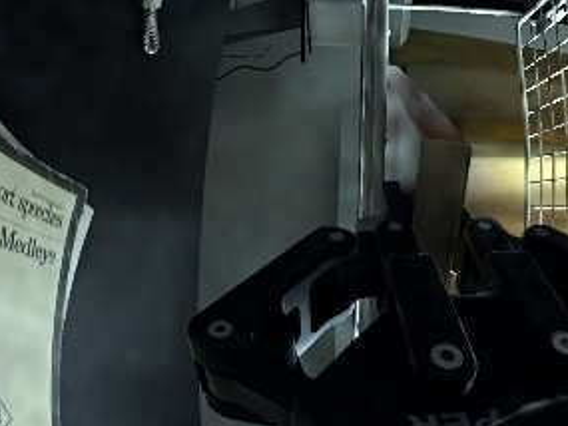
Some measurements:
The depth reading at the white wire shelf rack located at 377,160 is 177 mm.
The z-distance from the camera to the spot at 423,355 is 70 mm.
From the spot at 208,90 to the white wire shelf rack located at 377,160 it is 369 mm.
